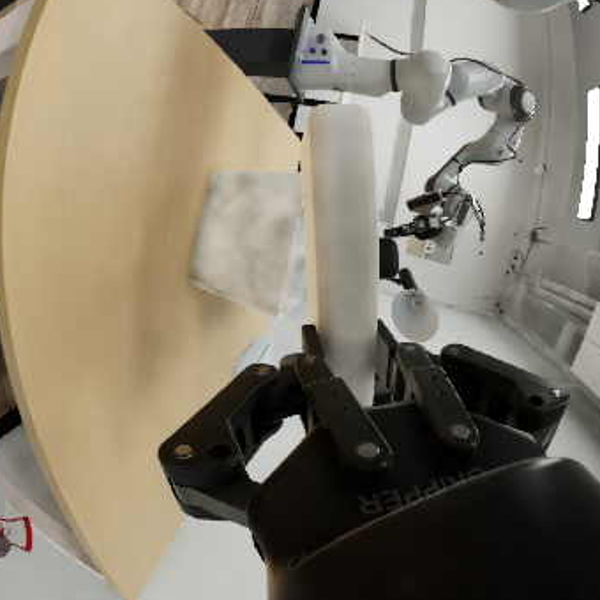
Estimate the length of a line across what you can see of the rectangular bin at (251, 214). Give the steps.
Actual span ≈ 19.9 cm
Opposite edges: (248, 171), (248, 307)
Apparent span = 307 - 171 = 136 px
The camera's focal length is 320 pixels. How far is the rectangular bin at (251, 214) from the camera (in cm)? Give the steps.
Depth = focal length · actual span / apparent span = 320 · 19.9 / 136 = 46.8 cm
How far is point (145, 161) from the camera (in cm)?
29.4
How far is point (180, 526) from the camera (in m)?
0.639
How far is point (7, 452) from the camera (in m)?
0.623
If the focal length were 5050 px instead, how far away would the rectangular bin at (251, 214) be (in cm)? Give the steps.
Depth = focal length · actual span / apparent span = 5050 · 19.9 / 136 = 738.9 cm
